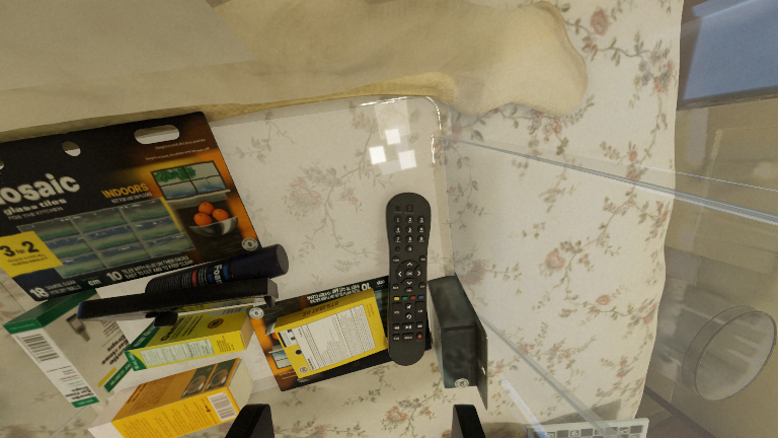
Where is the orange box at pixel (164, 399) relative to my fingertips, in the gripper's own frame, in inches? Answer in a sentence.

Using the gripper's own axes, the move from the fingertips to the orange box at pixel (164, 399) is 9.1 inches left, 6.5 inches down and 5.4 inches forward.

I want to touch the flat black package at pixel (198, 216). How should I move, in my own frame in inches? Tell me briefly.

Estimate: 6.5 inches left, 1.4 inches up and 5.9 inches forward.

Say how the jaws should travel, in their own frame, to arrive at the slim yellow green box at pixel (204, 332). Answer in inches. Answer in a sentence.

The hand-frame displacement from the fingertips to the slim yellow green box at pixel (204, 332) is 7.0 inches left, 3.3 inches down and 5.5 inches forward.

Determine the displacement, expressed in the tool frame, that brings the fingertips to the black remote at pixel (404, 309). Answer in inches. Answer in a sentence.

Measured from the fingertips in the tool frame, the black remote at pixel (404, 309) lies 1.0 inches right, 2.9 inches down and 6.6 inches forward.

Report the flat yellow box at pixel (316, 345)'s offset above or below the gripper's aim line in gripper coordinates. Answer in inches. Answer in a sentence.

In the tool frame, the vertical correction needed to align with the flat yellow box at pixel (316, 345) is 4.5 inches down.

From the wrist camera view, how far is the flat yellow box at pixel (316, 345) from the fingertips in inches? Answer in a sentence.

The gap is 8.3 inches.

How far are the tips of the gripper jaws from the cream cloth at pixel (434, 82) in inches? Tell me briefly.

9.2 inches in a straight line.

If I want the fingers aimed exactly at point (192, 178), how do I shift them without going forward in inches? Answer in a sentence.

Shift 6.3 inches left and 2.7 inches up.

